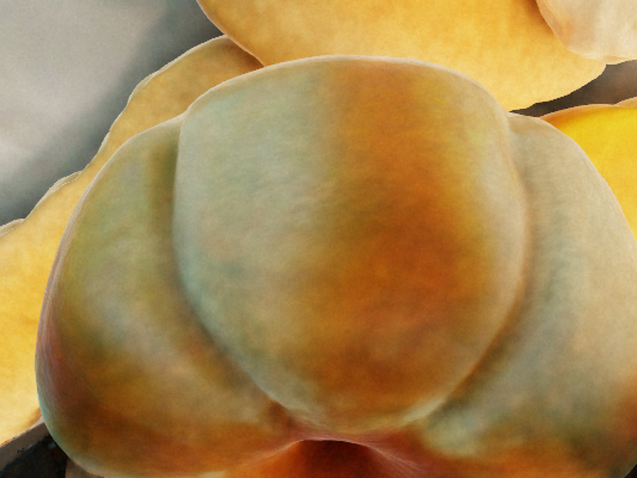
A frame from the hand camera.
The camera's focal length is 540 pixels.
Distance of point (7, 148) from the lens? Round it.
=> approximately 20 cm
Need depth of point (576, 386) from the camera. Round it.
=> approximately 6 cm
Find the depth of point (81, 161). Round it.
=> approximately 20 cm
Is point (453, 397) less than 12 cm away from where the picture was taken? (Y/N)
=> Y
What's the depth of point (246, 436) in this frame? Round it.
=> approximately 6 cm
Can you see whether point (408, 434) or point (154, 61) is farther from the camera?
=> point (154, 61)
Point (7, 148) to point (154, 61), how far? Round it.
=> approximately 7 cm
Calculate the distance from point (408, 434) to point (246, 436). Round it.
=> approximately 2 cm
